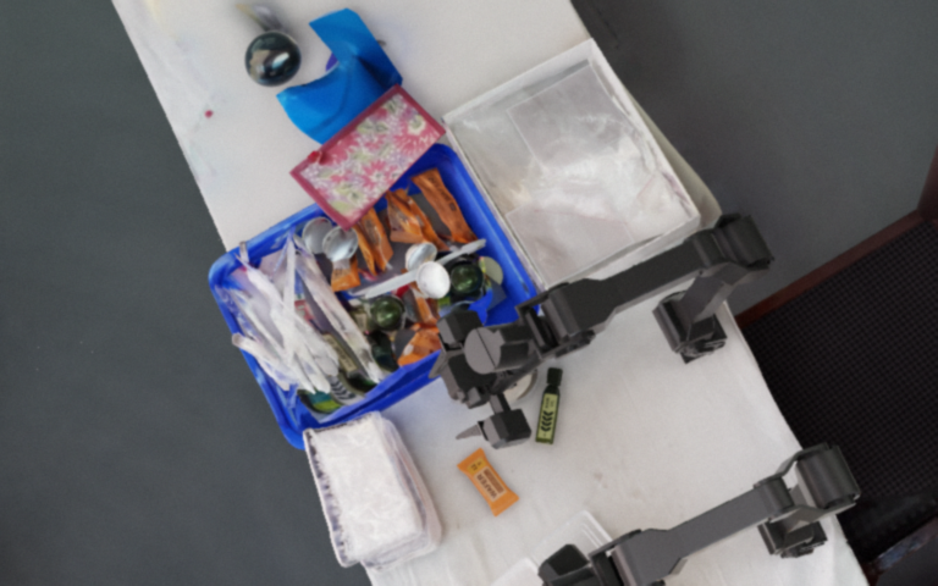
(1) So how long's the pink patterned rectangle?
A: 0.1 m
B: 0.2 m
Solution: B
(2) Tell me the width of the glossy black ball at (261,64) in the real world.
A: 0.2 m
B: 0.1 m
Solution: B
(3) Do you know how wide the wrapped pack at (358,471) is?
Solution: 0.1 m
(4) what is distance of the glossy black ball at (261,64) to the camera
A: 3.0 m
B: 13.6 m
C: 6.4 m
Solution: A
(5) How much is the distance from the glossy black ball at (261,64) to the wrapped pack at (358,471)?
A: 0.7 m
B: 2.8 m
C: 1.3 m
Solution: A
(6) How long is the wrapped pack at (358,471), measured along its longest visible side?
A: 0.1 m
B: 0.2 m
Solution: B
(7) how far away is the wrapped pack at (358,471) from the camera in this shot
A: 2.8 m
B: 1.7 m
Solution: A
